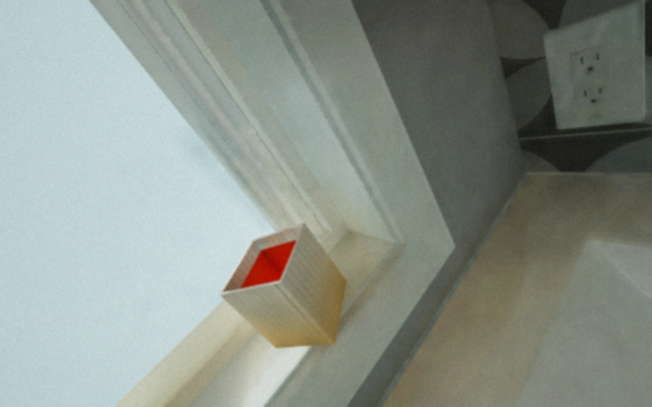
Prompt: the camera and the small square cup @ [270, 293] more than 10 in apart? Yes or no?
Response: No.

Prompt: Depth to the spot at [323, 285], please. (Unit: inches)
Response: 9.5 in.

Prompt: please estimate depth for the spot at [223, 316]
(Unit: inches)
Response: 10.8 in.

Prompt: From this vantage point, how far off is the spot at [243, 295] in inches?
Response: 8.6 in.

Prompt: please estimate depth for the spot at [181, 80]
(Unit: inches)
Response: 9.3 in.

